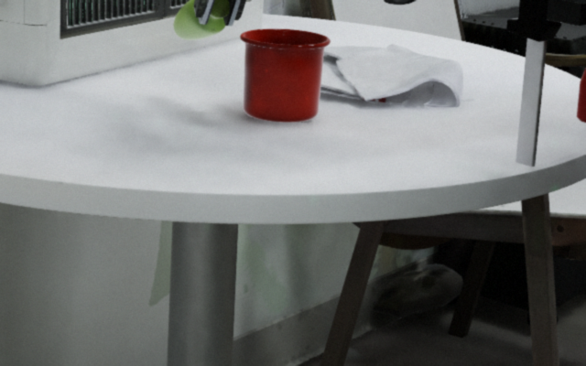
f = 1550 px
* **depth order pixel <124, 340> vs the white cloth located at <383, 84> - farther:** Pixel <124, 340>
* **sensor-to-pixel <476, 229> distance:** 2.47m
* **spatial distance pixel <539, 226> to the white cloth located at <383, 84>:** 0.74m
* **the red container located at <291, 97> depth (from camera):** 1.56m
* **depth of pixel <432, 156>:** 1.48m
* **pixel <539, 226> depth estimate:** 2.36m
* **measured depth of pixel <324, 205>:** 1.34m
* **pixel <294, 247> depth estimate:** 2.81m
